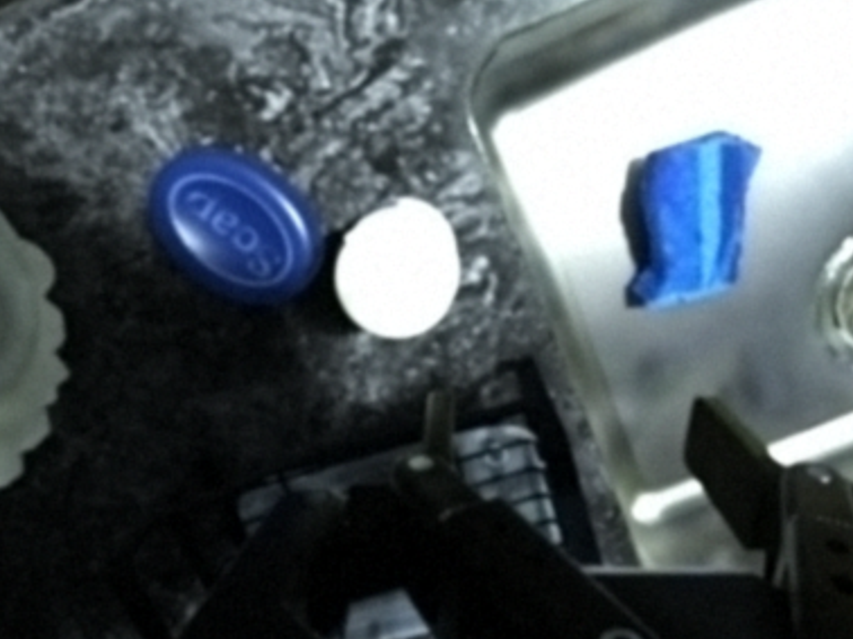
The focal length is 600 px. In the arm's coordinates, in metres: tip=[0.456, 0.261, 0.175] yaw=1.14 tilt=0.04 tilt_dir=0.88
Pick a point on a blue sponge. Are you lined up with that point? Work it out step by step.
Blue sponge: pixel (675, 206)
Spot straight below the gripper: (512, 300)
Error right in the picture ≈ 0.123 m
Error up in the picture ≈ 0.037 m
Picture right, in the arm's axes = (cos(yaw), sin(yaw)) = (cos(1.14), sin(1.14)) = (0.418, 0.909)
Picture up, in the arm's axes = (-sin(yaw), cos(yaw)) = (-0.909, 0.418)
Move = error right × picture right + error up × picture up = 0.123 × (0.418, 0.909) + 0.037 × (-0.909, 0.418) = (0.018, 0.127) m
Target = tip + move = (0.456, 0.261) + (0.018, 0.127) = (0.474, 0.388) m
Length of the move = √(0.018² + 0.127²) = 0.128 m
Lined up (within 0.02 m)? 0.128 ≥ 0.02, so no
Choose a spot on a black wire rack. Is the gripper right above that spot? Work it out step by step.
Black wire rack: pixel (344, 470)
Spot straight below the gripper: (512, 300)
Error right in the picture ≈ -0.083 m
Error up in the picture ≈ -0.089 m
Picture right, in the arm's axes = (cos(yaw), sin(yaw)) = (cos(1.14), sin(1.14)) = (0.418, 0.909)
Picture up, in the arm's axes = (-sin(yaw), cos(yaw)) = (-0.909, 0.418)
Move = error right × picture right + error up × picture up = -0.083 × (0.418, 0.909) + (-0.089) × (-0.909, 0.418) = (0.046, -0.113) m
Target = tip + move = (0.456, 0.261) + (0.046, -0.113) = (0.502, 0.148) m
Length of the move = √(0.046² + (-0.113)²) = 0.122 m
Lined up (within 0.02 m)? 0.122 ≥ 0.02, so no
